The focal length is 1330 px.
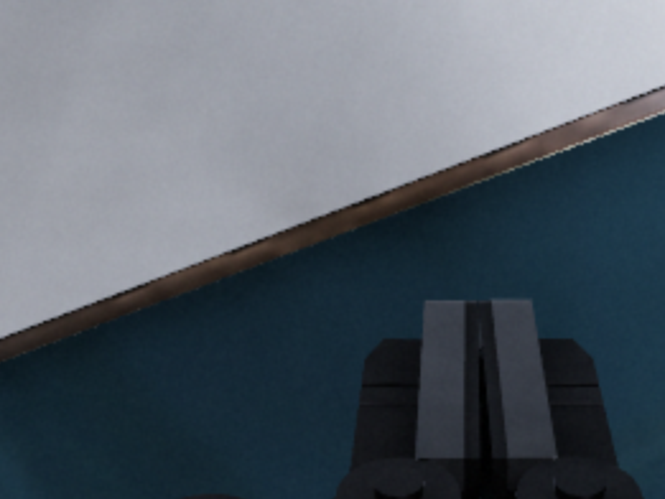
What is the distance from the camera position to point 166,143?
18.6 cm

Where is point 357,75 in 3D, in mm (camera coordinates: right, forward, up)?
(3, 179, 24)

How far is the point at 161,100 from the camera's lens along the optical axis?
0.599 ft

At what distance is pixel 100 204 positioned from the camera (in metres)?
0.191

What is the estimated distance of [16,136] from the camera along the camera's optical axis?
0.186 m

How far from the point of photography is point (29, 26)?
0.179 metres

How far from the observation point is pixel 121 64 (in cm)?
18.1

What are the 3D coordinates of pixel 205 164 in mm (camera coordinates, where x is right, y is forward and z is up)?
(-18, 187, 12)

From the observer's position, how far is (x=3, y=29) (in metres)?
0.179

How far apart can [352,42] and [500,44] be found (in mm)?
20

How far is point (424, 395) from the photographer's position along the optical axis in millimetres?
145

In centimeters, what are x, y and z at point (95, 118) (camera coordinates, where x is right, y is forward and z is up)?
(-3.2, 18.4, 1.8)

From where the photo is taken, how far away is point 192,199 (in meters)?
0.189
